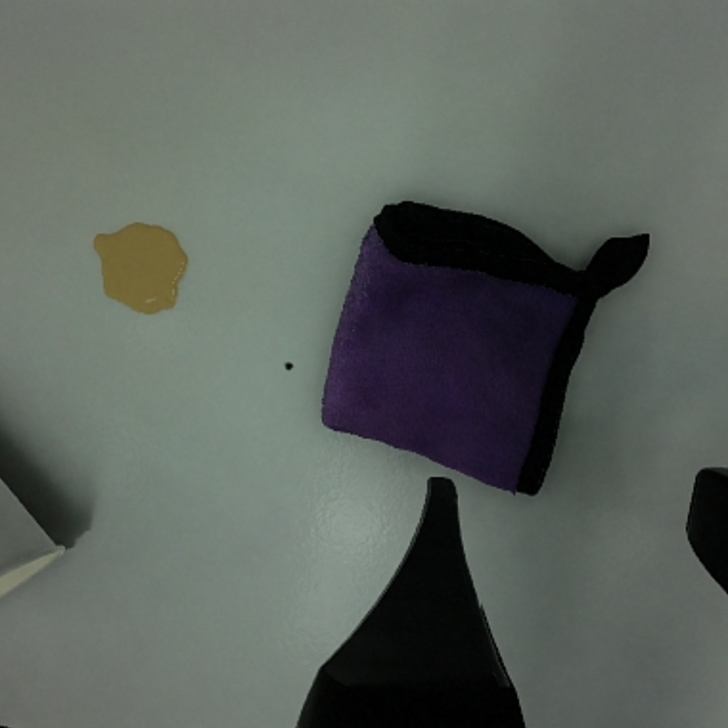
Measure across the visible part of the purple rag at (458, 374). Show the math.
Physical size ≈ 11.2 cm
Opposite edges: (429, 457), (511, 227)
Size in the image = sqrt((511 - 429)^2 + (457 - 227)^2) = 244 px
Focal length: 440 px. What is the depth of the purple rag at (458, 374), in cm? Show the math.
Distance = focal length * physical size / size in the image = 440 * 11.2 / 244 = 20.2 cm
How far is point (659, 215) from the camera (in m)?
0.207
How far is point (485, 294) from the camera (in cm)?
19.8
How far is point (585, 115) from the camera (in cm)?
20.4
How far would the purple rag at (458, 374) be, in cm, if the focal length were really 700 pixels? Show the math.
Distance = focal length * physical size / size in the image = 700 * 11.2 / 244 = 32.1 cm
